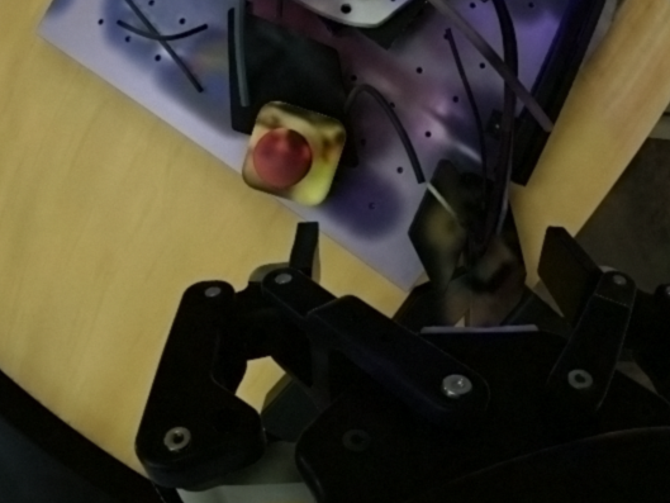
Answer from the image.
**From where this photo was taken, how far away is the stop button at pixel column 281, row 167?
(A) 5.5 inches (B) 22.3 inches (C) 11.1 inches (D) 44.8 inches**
C

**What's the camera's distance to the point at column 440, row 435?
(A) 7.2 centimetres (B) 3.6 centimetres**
A

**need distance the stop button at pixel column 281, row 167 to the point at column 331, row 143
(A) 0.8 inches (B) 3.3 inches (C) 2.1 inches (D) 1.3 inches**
C

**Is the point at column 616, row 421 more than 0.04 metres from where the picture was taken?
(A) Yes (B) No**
A

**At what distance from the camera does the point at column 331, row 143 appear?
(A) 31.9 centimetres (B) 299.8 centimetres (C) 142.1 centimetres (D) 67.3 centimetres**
A

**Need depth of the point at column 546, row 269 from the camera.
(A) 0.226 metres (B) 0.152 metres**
B

